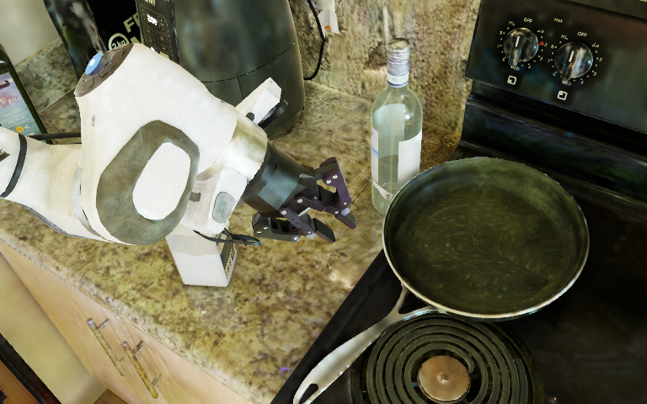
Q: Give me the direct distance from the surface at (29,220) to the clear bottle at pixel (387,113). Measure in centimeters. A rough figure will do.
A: 65 cm
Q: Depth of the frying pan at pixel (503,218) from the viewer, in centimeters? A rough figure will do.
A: 90 cm
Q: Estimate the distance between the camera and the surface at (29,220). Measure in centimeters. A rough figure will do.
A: 106 cm
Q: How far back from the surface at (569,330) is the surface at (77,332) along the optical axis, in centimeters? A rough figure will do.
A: 64 cm
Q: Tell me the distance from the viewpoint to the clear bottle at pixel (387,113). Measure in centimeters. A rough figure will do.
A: 87 cm
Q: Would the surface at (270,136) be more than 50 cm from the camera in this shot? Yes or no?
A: yes
